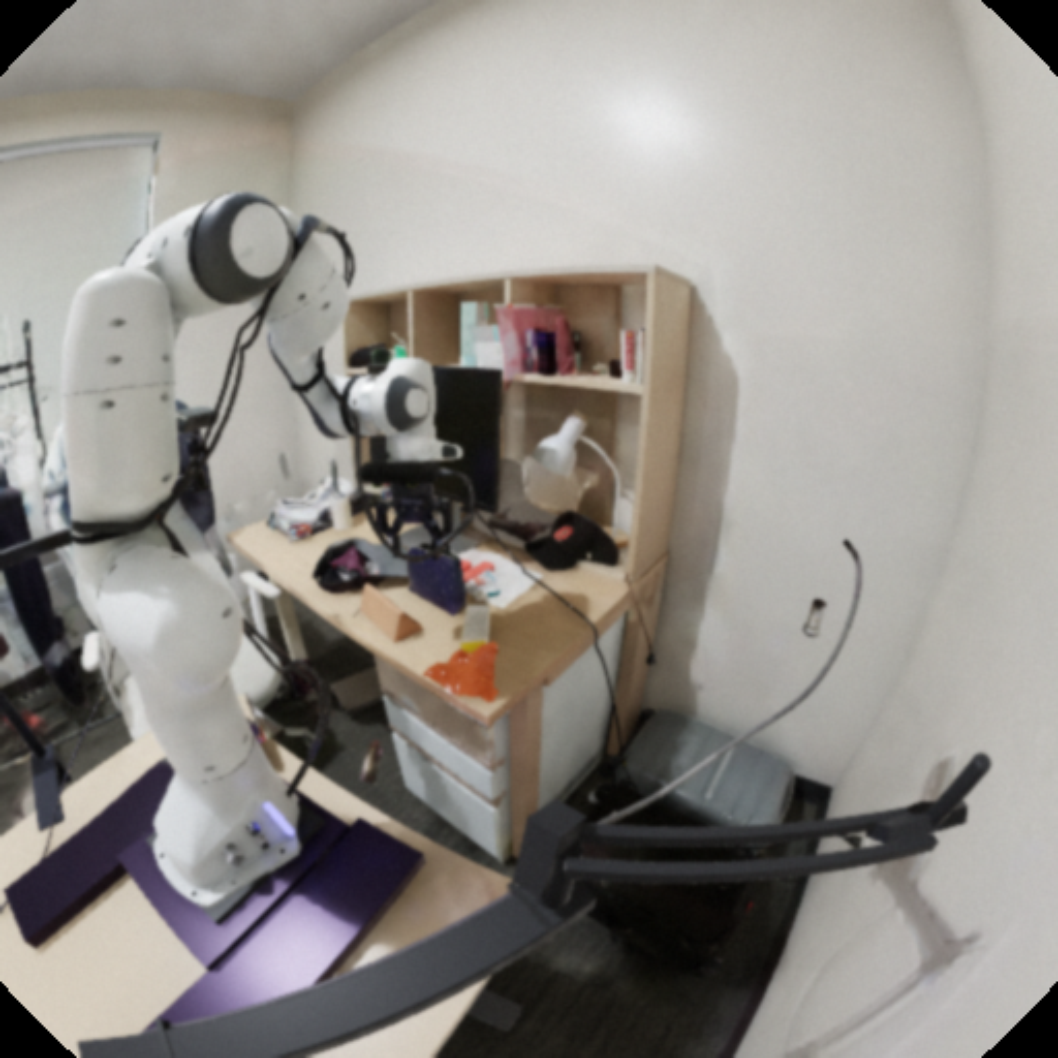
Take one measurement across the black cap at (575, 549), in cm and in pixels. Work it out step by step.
True span ≈ 16.9 cm
Edges: (553, 572), (599, 526)
Span in pixels = √((599 − 553)² + (572 − 526)²) = 65 px
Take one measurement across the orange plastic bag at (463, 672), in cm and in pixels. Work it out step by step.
True span ≈ 12.7 cm
Edges: (424, 672), (493, 672)
Span in pixels = 493 − 424 = 69 px
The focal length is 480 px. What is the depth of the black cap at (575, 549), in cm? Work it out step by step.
Depth = focal length × true span / span in pixels = 480 × 16.9 / 65 = 124.8 cm
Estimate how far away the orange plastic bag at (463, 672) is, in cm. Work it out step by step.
Depth = focal length × true span / span in pixels = 480 × 12.7 / 69 = 88.3 cm
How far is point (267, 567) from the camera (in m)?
1.23
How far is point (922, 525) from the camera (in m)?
0.89
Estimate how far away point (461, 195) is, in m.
1.37
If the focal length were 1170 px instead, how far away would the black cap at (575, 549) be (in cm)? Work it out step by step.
Depth = focal length × true span / span in pixels = 1170 × 16.9 / 65 = 304.2 cm
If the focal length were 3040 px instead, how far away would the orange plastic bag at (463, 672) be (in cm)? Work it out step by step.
Depth = focal length × true span / span in pixels = 3040 × 12.7 / 69 = 559.5 cm
